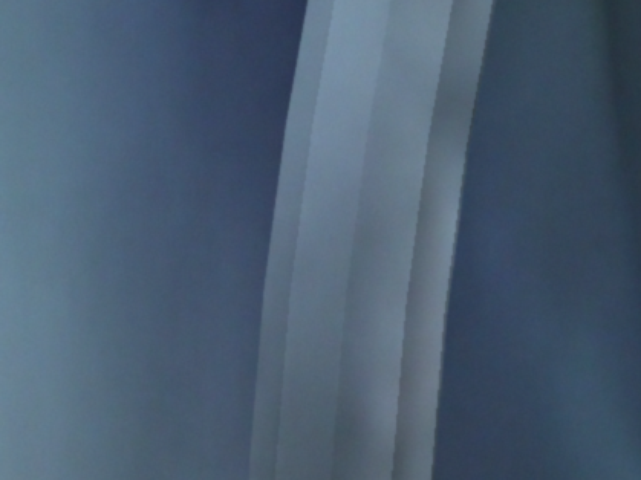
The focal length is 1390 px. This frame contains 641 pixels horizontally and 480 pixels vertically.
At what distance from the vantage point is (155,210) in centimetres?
15.2

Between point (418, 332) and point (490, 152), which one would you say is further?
point (490, 152)

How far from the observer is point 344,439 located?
8.5 centimetres

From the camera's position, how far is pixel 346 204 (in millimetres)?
86

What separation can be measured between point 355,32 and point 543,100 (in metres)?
0.059

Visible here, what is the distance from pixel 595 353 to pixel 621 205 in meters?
0.015

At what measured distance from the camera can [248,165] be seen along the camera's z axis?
0.491ft

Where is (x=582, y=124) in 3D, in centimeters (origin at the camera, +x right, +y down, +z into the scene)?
(2.7, -1.2, 14.1)

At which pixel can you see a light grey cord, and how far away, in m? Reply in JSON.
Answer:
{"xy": [380, 58], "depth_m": 0.086}

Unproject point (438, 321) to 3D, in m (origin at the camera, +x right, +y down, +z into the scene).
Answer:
(0.008, 0.005, 0.088)

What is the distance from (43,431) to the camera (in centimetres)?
15.1

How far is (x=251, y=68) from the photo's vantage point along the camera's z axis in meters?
0.151

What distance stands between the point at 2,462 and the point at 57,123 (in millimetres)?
38

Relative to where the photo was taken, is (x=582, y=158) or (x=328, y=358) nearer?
(x=328, y=358)

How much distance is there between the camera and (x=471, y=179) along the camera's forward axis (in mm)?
143

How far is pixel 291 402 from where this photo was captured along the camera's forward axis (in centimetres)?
8.7

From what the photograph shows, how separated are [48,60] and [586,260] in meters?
0.065
